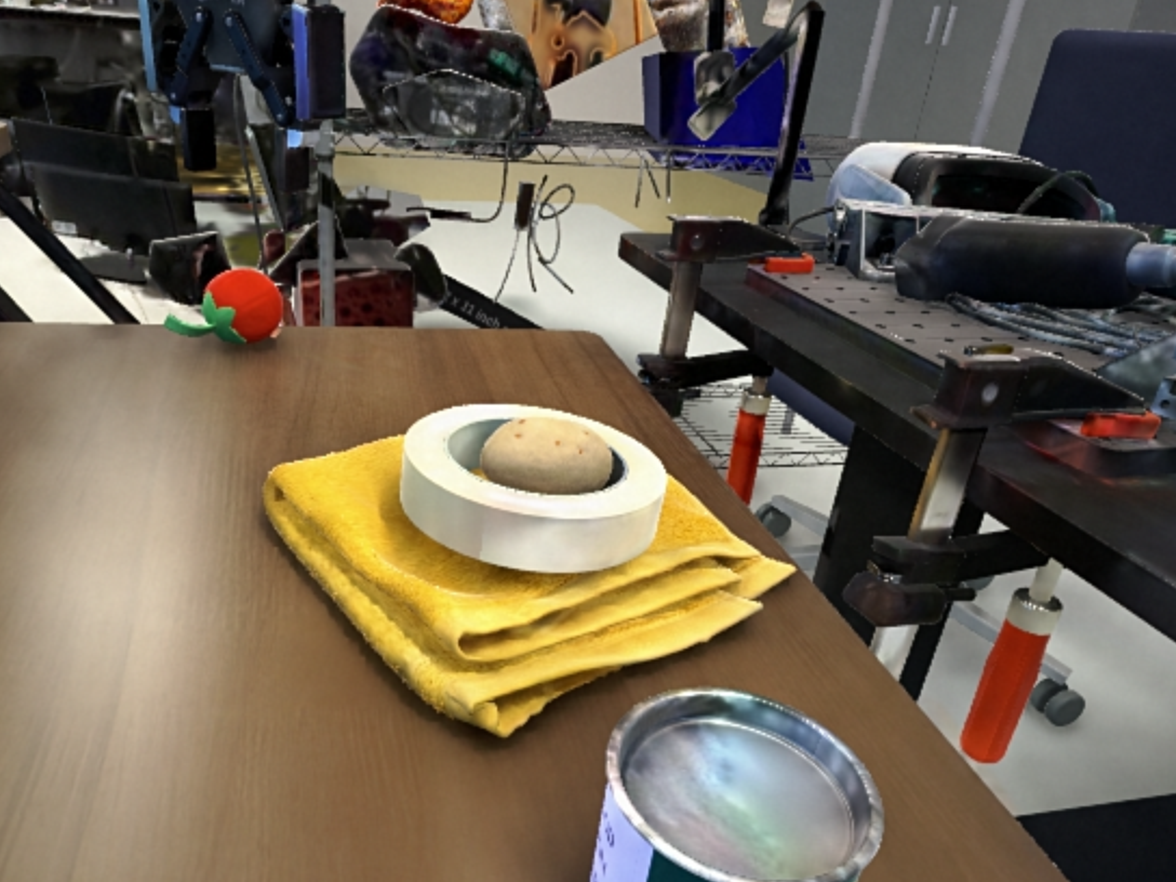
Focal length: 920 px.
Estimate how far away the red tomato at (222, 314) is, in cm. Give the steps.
Physical size: about 4.5 cm
Edge pixels: (222, 272), (222, 341)
Size in pixels = 341 - 272 = 69 px
Depth = focal length * physical size / size in pixels = 920 * 4.5 / 69 = 60.0 cm
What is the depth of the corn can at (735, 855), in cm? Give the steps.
Physical size: about 6.1 cm
Edge pixels: (598, 838), (860, 872)
Size in pixels = sqrt((860 - 598)^2 + (872 - 838)^2) = 264 px
Depth = focal length * physical size / size in pixels = 920 * 6.1 / 264 = 21.3 cm
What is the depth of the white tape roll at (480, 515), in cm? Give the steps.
Physical size: about 10.5 cm
Edge pixels: (402, 463), (658, 514)
Size in pixels = sqrt((658 - 402)^2 + (514 - 463)^2) = 261 px
Depth = focal length * physical size / size in pixels = 920 * 10.5 / 261 = 37.0 cm
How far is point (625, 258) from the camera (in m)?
0.715
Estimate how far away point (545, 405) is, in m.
0.571
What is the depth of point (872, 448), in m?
0.553
